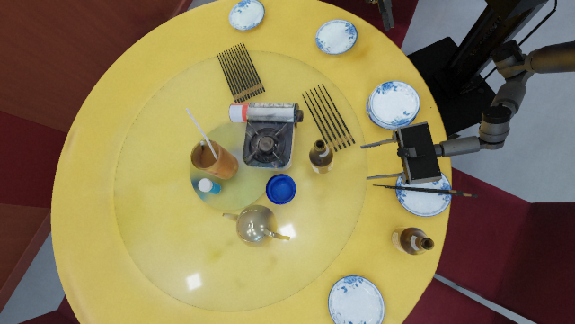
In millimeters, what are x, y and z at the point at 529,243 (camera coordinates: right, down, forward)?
(890, 299, 925)

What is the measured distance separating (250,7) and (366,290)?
121.9 centimetres

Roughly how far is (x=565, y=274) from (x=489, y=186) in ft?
1.214

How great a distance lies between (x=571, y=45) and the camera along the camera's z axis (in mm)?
545

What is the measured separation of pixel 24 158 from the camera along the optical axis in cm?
125.9

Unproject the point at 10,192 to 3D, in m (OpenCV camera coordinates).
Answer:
(-1.352, 0.147, 1.227)

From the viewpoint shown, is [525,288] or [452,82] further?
[452,82]

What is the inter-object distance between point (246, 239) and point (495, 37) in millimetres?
1206

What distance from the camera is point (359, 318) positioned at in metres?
0.760

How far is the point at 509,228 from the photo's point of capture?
3.269 feet

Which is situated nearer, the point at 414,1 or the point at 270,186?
the point at 270,186

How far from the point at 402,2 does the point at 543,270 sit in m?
1.228

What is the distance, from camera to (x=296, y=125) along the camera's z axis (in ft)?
2.889

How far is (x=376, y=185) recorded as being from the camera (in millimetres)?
825

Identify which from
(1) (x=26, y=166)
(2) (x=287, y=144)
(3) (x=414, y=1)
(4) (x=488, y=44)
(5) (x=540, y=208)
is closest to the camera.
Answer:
(2) (x=287, y=144)

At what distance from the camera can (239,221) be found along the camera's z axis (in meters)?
0.773

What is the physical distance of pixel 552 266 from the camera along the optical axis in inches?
31.90
